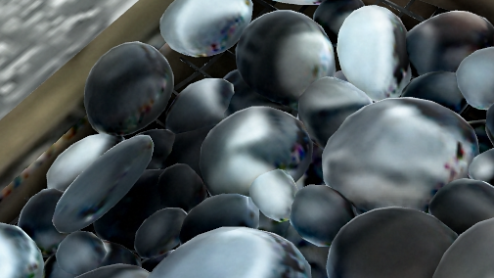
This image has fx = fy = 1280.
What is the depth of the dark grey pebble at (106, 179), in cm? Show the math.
True size ≈ 2.9 cm
Edges: (56, 230), (149, 137)
Size in pixels = √((149 - 56)² + (230 - 137)²) = 132 px
Distance = focal length · true size / size in pixels = 1280 · 2.9 / 132 = 28.1 cm
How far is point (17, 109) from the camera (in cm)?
31.2
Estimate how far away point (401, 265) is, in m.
0.24
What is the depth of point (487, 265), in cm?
23.6
